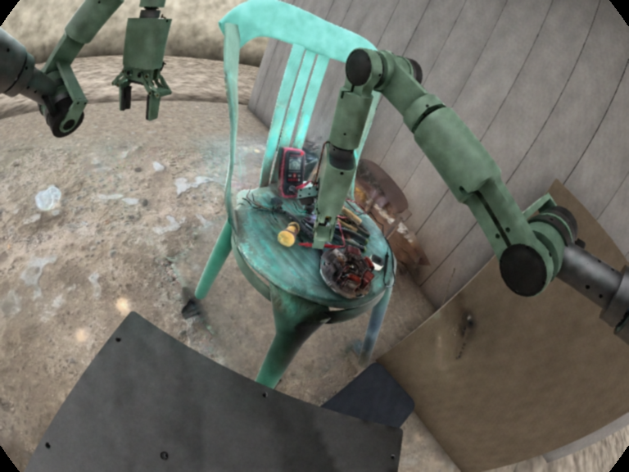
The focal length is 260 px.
[request] How far does the stator plate near (x=349, y=262) lie from the point of view of this shot (meters)? Just the number.
[reply] 0.523
[request] What's the camera depth reading for pixel (x=582, y=313) (meters)? Just the number.
[reply] 0.349
[request] What is the distance between the camera and pixel (x=414, y=3) (meters)? Just the number.
[reply] 0.937
[request] Give me the range from the camera to pixel (x=260, y=155). Answer in meters. Just the number.
[reply] 1.762
[request] what is the distance from camera to pixel (x=379, y=219) minus the distance to pixel (x=455, y=355)
Answer in meters. Just the number.
[reply] 0.723
[request] Give me the direct distance from pixel (x=90, y=203) to the stator plate near (x=349, y=262). Answer in meters. Just the number.
[reply] 1.166
[request] From the camera's point of view, is pixel (x=147, y=367) or pixel (x=90, y=203) farther away?
[reply] pixel (x=90, y=203)
